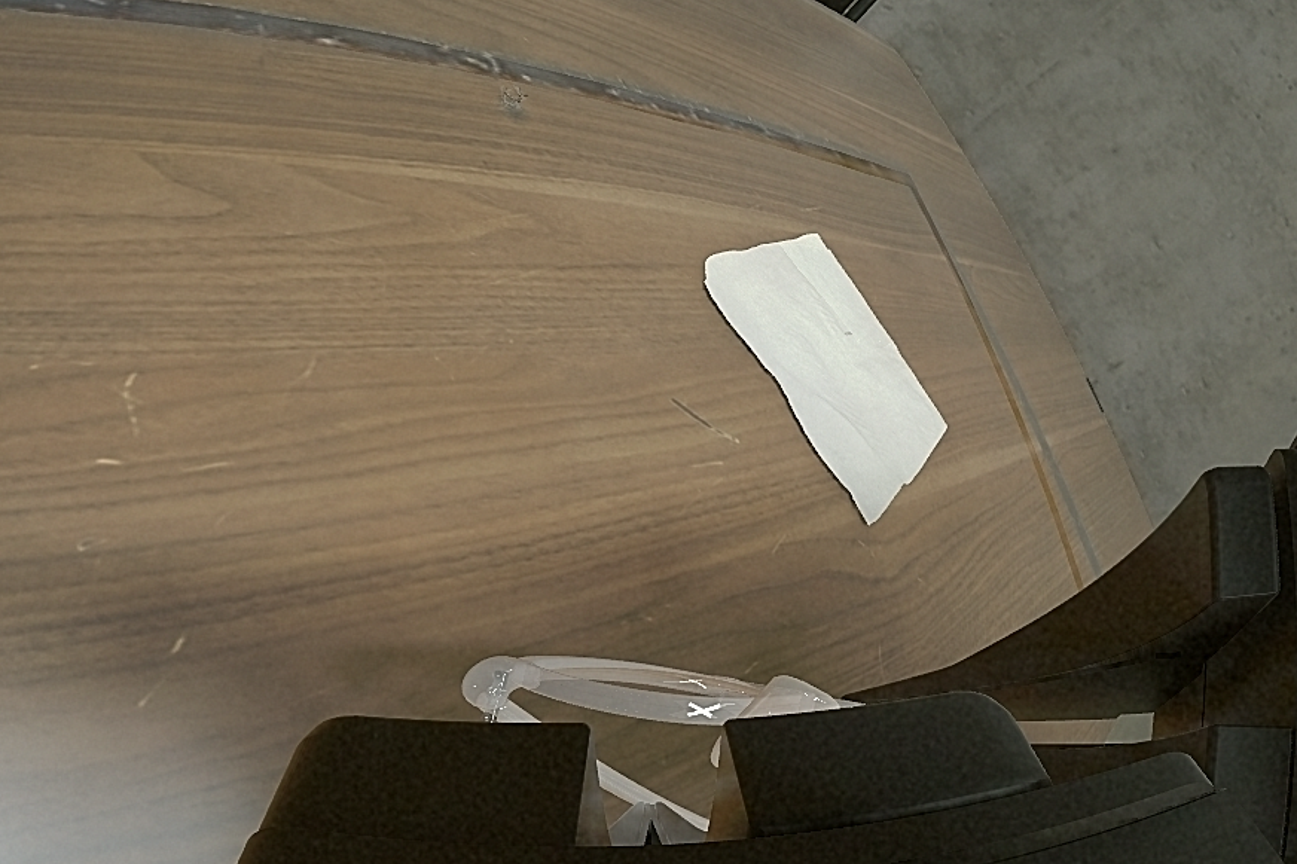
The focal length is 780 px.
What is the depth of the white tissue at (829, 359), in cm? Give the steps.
Physical size ≈ 15.6 cm
Opposite edges: (753, 247), (912, 480)
Size in pixels = √((912 − 753)² + (480 − 247)²) = 282 px
Distance from the camera = focal length × physical size / size in pixels = 780 × 15.6 / 282 = 43.1 cm
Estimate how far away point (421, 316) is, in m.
0.271
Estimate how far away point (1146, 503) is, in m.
0.664
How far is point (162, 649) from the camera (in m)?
0.166
